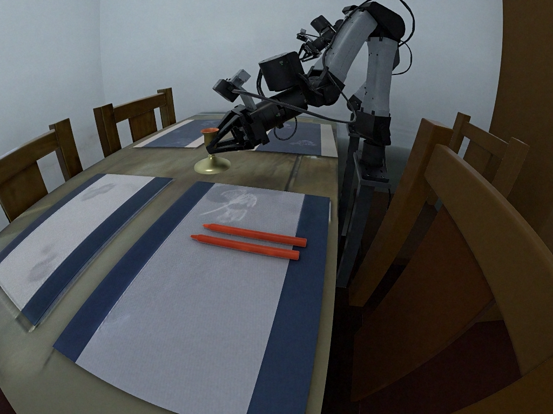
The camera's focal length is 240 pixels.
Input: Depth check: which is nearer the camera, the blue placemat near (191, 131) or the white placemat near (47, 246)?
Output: the white placemat
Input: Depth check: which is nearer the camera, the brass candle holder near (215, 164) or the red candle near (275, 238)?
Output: the red candle
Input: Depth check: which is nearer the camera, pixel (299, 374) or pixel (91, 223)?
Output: pixel (299, 374)
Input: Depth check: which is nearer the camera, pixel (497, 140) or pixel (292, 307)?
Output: pixel (292, 307)
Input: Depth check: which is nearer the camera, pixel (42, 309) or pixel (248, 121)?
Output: pixel (42, 309)
